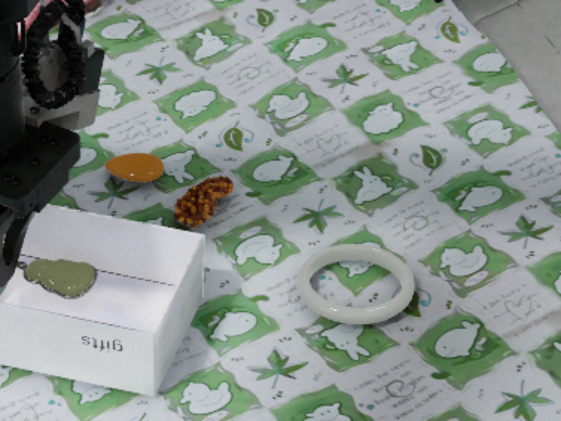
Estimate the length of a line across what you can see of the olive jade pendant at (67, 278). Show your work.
True span ≈ 4.4 cm
Edges: (22, 272), (95, 283)
Span in the image = √((95 − 22)² + (283 − 272)²) = 74 px
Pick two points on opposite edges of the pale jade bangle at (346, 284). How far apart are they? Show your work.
True span ≈ 6.9 cm
Edges: (297, 284), (413, 284)
Span in the image = 413 − 297 = 116 px
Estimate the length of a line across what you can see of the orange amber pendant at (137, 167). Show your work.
True span ≈ 3.7 cm
Edges: (106, 167), (163, 167)
Span in the image = 163 − 106 = 57 px
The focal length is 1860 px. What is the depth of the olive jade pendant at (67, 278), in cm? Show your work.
Distance from the camera = focal length × true span / span in the image = 1860 × 4.4 / 74 = 110.6 cm
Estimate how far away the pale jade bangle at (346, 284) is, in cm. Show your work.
Distance from the camera = focal length × true span / span in the image = 1860 × 6.9 / 116 = 110.6 cm
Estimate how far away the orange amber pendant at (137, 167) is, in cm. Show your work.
Distance from the camera = focal length × true span / span in the image = 1860 × 3.7 / 57 = 120.7 cm
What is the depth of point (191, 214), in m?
1.158
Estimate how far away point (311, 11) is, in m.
1.351
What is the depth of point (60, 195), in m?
1.194
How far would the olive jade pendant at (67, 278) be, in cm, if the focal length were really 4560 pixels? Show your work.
Distance from the camera = focal length × true span / span in the image = 4560 × 4.4 / 74 = 271.1 cm
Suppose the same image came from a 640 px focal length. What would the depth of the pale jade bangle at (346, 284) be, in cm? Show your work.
Distance from the camera = focal length × true span / span in the image = 640 × 6.9 / 116 = 38.1 cm
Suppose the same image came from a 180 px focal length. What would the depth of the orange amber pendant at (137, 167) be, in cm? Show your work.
Distance from the camera = focal length × true span / span in the image = 180 × 3.7 / 57 = 11.7 cm
